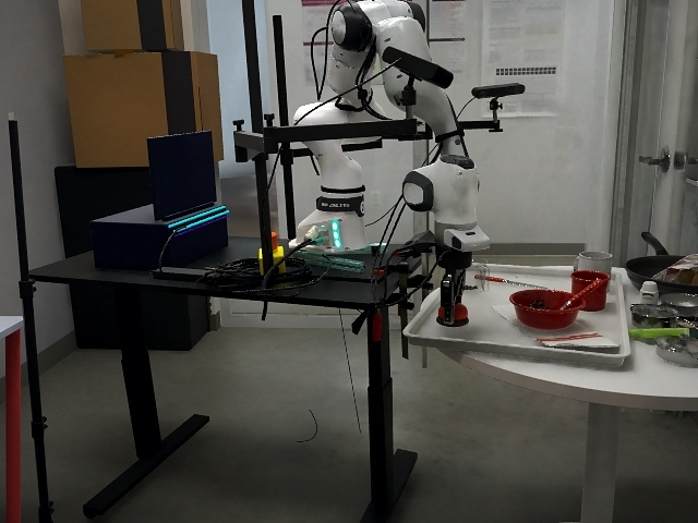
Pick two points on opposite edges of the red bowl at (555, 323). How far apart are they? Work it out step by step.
Physical size: about 13.7 cm
Edge pixels: (514, 309), (579, 309)
Apparent size = 579 - 514 = 65 px
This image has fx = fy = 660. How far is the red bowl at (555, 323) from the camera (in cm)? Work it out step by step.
Depth = focal length * physical size / apparent size = 660 * 13.7 / 65 = 139.1 cm
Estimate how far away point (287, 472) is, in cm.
226.9
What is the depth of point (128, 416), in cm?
270.0
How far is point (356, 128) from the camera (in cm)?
114.3
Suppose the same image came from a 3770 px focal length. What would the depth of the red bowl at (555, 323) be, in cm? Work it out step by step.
Depth = focal length * physical size / apparent size = 3770 * 13.7 / 65 = 794.6 cm
